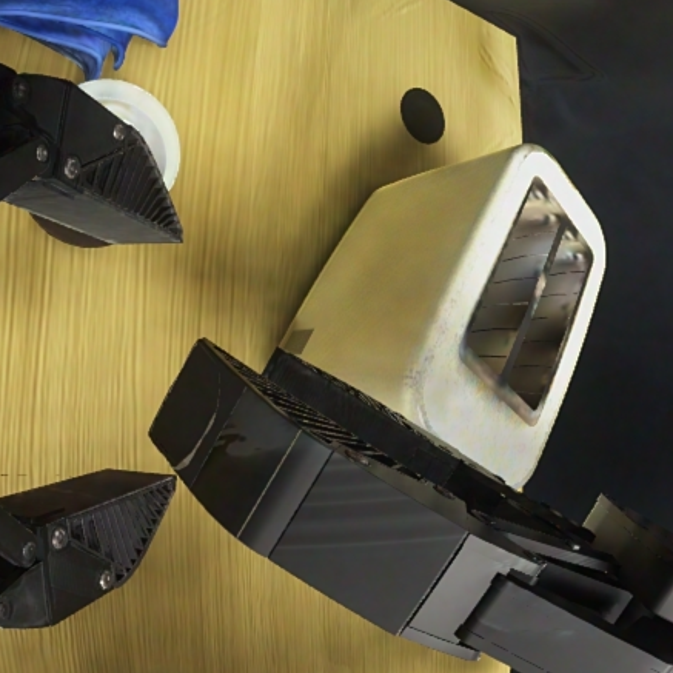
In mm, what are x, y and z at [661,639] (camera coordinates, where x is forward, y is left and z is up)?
(109, -70, -68)

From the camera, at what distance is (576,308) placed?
400mm

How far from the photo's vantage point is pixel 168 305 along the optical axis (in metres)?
0.404

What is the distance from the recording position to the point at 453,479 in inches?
7.43

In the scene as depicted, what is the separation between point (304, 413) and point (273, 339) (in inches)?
12.85

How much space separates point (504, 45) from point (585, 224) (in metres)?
0.334

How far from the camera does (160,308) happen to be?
1.315ft

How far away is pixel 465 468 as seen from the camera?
186 millimetres

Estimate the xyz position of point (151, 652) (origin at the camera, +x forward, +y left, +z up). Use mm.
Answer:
(382, 135, -226)

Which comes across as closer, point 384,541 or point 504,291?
point 384,541

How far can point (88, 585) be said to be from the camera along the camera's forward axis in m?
0.131

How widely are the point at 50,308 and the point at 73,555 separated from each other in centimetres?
26.9

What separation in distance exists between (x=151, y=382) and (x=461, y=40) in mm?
468

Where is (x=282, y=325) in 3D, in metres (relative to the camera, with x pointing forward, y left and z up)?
(0.455, 0.041, 0.008)

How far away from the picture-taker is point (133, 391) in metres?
0.388

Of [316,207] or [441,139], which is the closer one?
[316,207]

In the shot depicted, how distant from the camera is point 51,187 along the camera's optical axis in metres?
0.124

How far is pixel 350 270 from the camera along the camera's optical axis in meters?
0.426

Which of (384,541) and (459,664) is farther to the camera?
(459,664)

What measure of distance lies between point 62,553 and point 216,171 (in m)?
0.348

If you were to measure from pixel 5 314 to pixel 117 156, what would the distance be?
0.244m

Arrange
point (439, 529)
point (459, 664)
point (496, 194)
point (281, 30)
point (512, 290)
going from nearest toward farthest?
1. point (439, 529)
2. point (496, 194)
3. point (512, 290)
4. point (281, 30)
5. point (459, 664)

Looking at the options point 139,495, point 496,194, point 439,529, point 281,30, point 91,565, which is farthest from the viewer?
point 281,30
